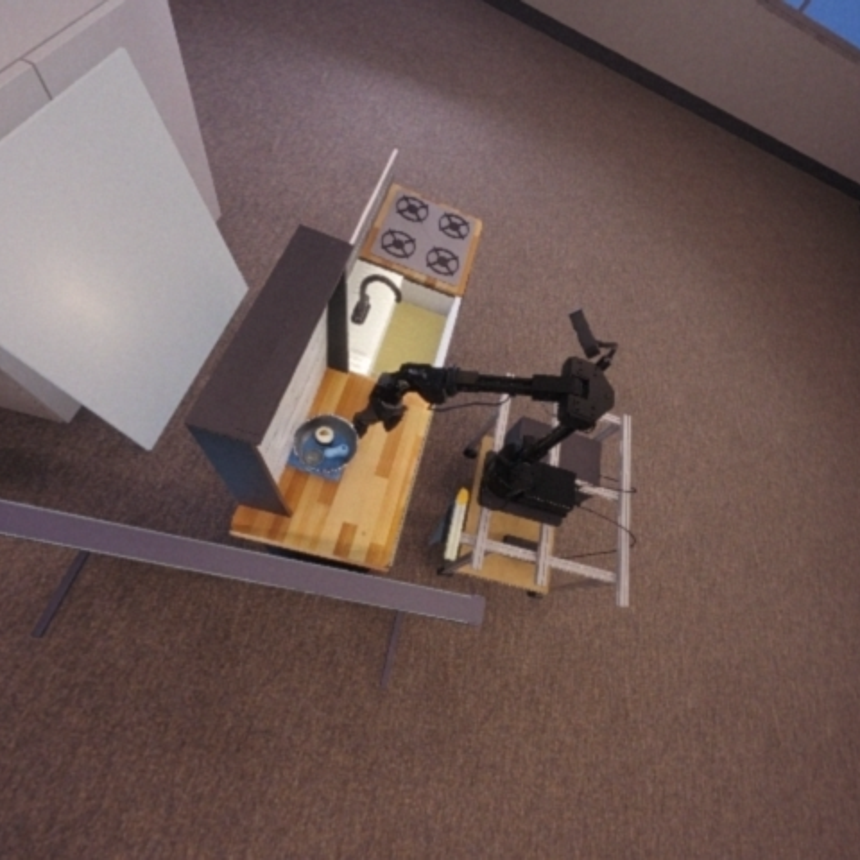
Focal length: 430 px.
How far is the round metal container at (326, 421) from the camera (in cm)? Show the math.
True size ≈ 11.4 cm
Edge pixels: (307, 467), (343, 419)
Size in the image = √((343 - 307)² + (467 - 419)²) = 60 px
Distance = focal length × true size / size in the image = 430 × 11.4 / 60 = 81.7 cm
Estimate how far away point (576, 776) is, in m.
1.23
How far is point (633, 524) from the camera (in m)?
1.64
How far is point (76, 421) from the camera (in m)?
1.20
